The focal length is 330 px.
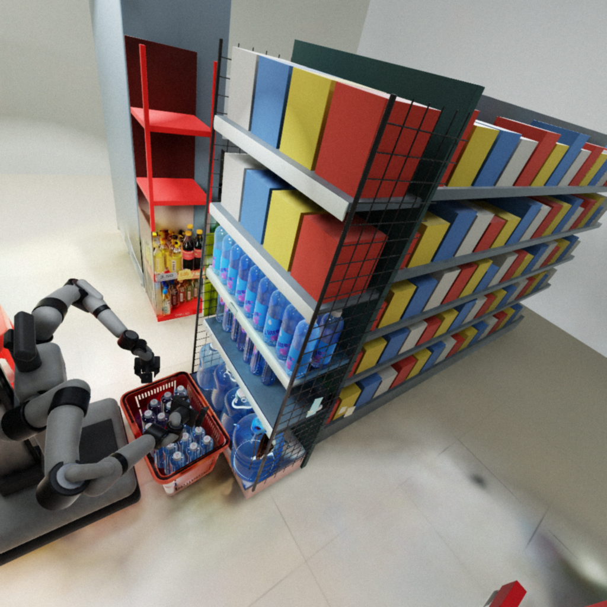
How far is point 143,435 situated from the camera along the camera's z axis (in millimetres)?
976

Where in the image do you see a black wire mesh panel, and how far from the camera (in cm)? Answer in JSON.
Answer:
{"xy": [380, 130], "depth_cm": 58.5}

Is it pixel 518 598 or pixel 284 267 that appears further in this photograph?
pixel 518 598

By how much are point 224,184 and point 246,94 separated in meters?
0.322

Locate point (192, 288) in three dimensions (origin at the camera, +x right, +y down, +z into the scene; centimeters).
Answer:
(-80.6, -11.0, 237.4)

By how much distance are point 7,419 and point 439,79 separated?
54.51 inches

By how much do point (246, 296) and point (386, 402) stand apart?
54.23 inches

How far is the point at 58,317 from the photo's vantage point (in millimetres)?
1073

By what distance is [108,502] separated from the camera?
125.1 centimetres

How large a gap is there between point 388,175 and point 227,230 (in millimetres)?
637

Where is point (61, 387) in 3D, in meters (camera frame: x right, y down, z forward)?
(-0.673, 0.235, 0.905)

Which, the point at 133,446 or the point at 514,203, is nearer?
the point at 133,446

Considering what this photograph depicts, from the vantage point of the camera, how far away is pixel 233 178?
3.702ft

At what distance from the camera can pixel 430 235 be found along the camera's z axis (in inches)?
44.47

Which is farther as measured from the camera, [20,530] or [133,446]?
[20,530]

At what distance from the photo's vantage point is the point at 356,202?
0.663 m

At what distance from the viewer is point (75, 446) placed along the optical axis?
806 mm

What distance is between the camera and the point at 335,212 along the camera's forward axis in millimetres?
711
